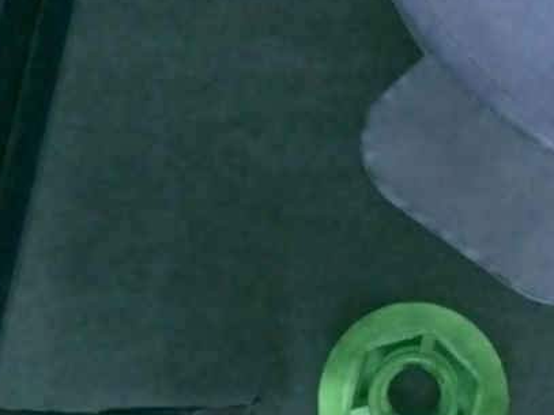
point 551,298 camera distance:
10.1cm
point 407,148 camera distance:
10.6cm
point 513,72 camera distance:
14.1cm
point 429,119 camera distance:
10.5cm
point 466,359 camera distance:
14.1cm
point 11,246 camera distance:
17.5cm
